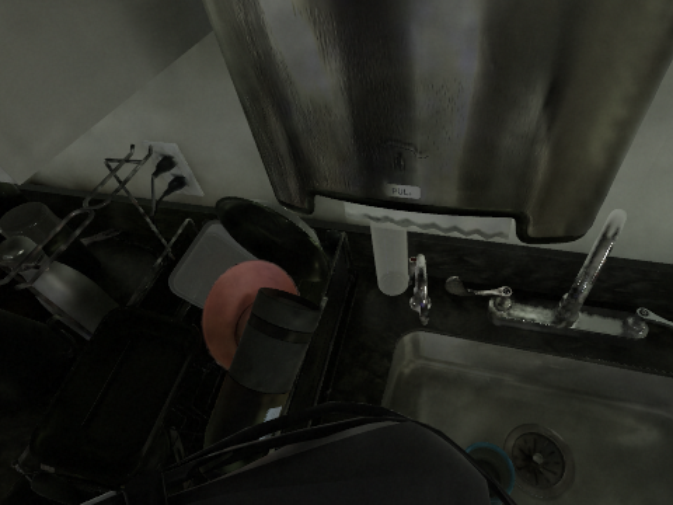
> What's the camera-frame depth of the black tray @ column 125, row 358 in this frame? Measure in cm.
56.4 centimeters.
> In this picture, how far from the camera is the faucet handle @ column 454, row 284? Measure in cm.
60.8 centimeters.
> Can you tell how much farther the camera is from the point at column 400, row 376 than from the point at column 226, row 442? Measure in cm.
60.7 centimeters.
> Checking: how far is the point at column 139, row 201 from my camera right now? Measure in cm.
86.8 centimeters.
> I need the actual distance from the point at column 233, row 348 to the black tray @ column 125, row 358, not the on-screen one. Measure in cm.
14.2 centimeters.
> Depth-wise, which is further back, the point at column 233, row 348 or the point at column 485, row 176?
The point at column 233, row 348.
